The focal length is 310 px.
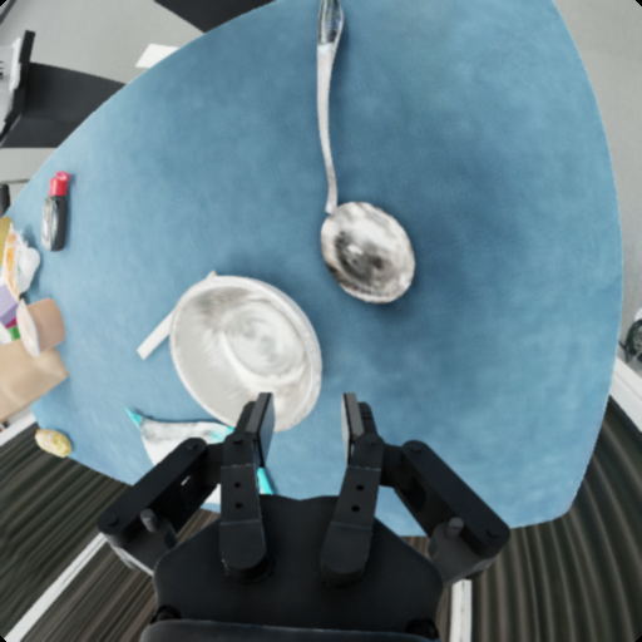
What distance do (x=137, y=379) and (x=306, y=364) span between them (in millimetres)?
249

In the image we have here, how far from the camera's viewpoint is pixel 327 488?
31.9 centimetres

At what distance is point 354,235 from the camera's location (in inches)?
8.73

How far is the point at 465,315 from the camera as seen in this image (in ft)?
0.720

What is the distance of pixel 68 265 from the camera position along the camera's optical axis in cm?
32.7

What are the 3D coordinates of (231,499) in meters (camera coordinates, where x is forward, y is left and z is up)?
(0.083, 0.028, -0.056)

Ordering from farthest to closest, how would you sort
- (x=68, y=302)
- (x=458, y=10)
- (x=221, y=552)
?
(x=68, y=302), (x=458, y=10), (x=221, y=552)

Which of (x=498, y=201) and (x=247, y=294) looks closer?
(x=498, y=201)

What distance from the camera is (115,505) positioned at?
0.249 ft

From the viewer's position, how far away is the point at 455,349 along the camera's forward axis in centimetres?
23.0

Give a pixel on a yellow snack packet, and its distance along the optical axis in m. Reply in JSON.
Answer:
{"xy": [52, 440], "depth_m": 0.485}

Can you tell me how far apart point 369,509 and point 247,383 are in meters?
0.218

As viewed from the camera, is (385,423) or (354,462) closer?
(354,462)

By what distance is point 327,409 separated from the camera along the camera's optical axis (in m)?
0.280

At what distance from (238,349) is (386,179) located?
19.3 cm

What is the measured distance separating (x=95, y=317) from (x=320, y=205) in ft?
1.093

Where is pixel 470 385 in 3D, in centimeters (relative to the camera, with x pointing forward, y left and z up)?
(23.6, -12.6, -5.4)

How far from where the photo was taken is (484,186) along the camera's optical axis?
18.5 cm

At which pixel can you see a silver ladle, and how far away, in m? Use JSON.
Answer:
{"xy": [349, 243], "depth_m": 0.224}

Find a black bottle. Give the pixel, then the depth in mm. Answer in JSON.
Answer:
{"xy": [52, 210], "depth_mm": 272}
